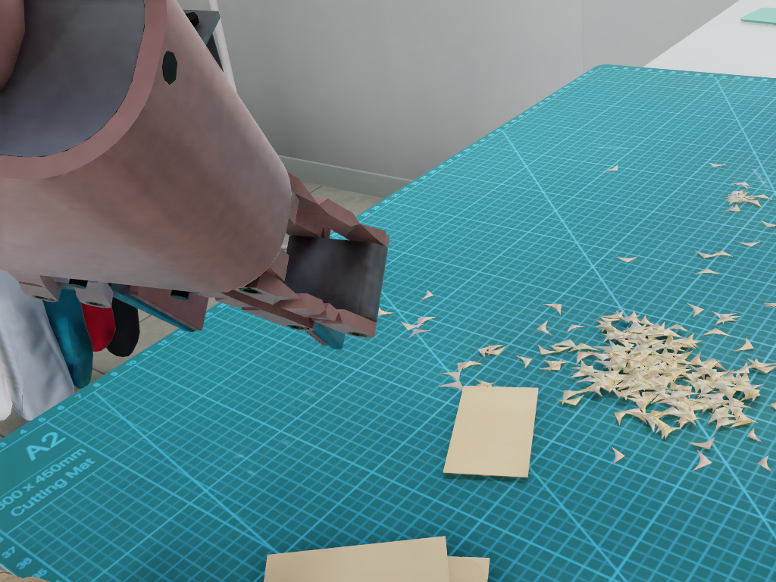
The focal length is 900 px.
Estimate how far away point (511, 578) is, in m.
0.298
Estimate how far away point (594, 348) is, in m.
0.402
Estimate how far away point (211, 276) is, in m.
0.198
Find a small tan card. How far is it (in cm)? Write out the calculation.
Location: (483, 427)
Endpoints: (454, 426), (532, 435)
Apparent size = √((532 - 454)² + (435 - 426)²) = 79 px
True size ≈ 3.2 cm
Depth = focal length × true size / apparent size = 900 × 3.2 / 79 = 36.5 cm
